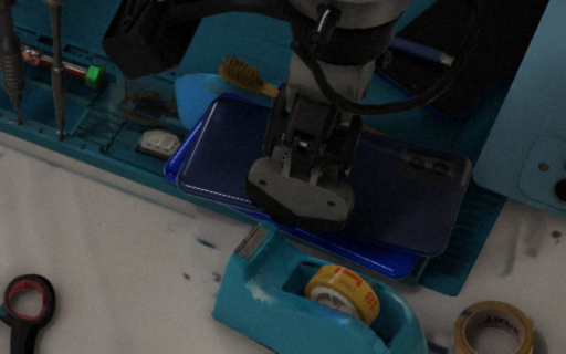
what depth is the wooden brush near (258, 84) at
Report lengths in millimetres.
1240 mm
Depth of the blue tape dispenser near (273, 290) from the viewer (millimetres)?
1119 mm
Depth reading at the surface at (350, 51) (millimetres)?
1050 mm
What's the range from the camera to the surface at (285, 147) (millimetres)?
1104 mm
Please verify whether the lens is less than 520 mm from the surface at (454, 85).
nope
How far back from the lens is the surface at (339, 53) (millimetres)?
1051 mm
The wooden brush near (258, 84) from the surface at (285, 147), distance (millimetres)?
143 mm
